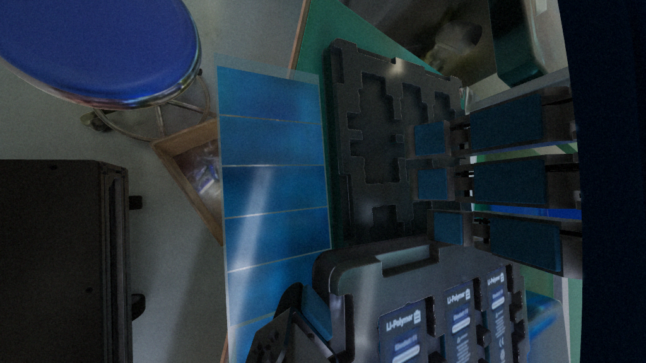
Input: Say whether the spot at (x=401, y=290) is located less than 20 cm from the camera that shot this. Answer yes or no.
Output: Yes.
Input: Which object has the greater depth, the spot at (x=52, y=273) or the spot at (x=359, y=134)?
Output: spot at (x=52, y=273)
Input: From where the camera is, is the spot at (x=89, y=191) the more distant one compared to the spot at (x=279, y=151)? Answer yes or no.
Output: Yes.
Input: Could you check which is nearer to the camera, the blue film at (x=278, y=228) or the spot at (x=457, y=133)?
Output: spot at (x=457, y=133)
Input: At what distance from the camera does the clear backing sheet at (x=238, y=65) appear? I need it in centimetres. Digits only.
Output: 17.5
